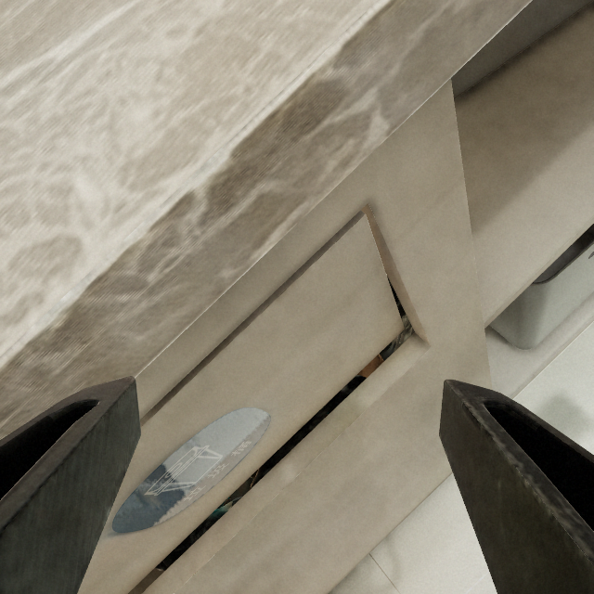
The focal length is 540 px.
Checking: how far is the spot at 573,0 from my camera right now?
572mm.
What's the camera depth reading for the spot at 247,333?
228mm.
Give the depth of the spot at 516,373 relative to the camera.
856mm.
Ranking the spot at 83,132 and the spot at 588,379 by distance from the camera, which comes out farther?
The spot at 588,379.
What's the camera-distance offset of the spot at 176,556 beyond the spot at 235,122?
323mm.
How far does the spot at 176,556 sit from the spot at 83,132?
399mm.
